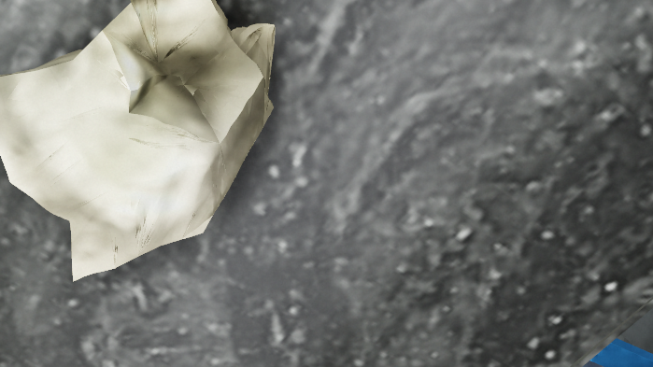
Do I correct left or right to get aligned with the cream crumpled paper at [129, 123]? left
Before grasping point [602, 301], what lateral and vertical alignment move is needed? 7.6 cm right and 8.1 cm down
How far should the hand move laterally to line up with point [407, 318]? 2.4 cm right
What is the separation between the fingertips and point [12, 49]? 11.9 cm
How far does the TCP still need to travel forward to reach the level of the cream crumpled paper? 6.1 cm
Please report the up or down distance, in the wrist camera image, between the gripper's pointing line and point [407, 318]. 8.8 cm down
